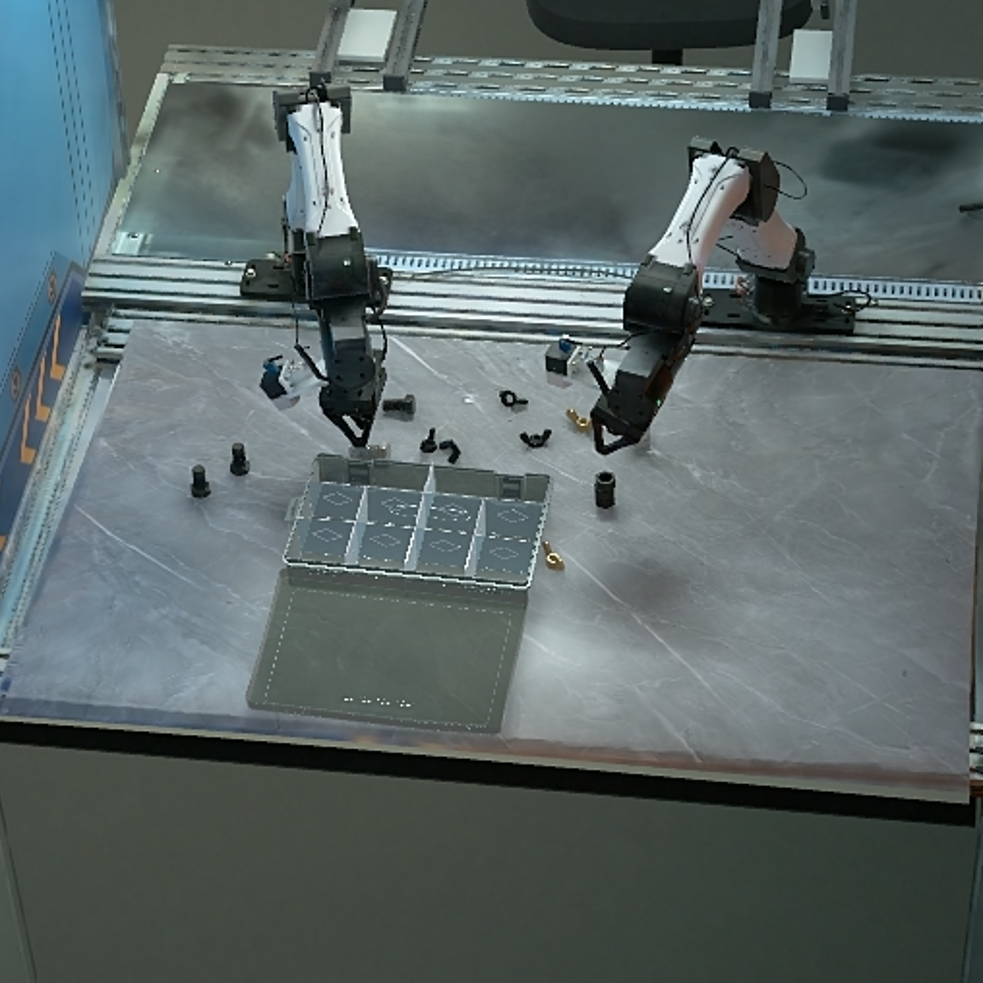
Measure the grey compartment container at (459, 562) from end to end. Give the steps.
Physical size ≈ 30.1 cm
Edge pixels: (278, 577), (528, 607)
Size in the image = √((528 - 278)² + (607 - 577)²) = 252 px
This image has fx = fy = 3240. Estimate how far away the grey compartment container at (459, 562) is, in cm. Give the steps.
Depth = focal length × physical size / size in the image = 3240 × 30.1 / 252 = 387.0 cm
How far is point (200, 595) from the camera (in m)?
3.908
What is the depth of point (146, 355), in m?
4.260
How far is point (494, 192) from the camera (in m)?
4.468
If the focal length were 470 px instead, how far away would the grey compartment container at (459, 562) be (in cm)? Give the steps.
Depth = focal length × physical size / size in the image = 470 × 30.1 / 252 = 56.1 cm
